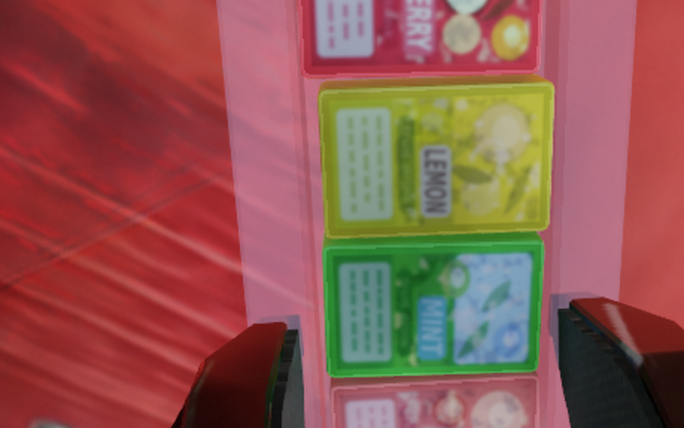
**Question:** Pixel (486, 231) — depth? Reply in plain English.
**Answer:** Pixel (486, 231) is at a depth of 9.9cm.

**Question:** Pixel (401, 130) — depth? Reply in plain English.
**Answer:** Pixel (401, 130) is at a depth of 9.6cm.

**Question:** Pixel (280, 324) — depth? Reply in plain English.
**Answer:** Pixel (280, 324) is at a depth of 10.2cm.

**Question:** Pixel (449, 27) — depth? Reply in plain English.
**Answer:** Pixel (449, 27) is at a depth of 9.4cm.

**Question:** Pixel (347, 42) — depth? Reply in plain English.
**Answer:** Pixel (347, 42) is at a depth of 9.4cm.

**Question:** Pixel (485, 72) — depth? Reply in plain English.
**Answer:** Pixel (485, 72) is at a depth of 9.5cm.

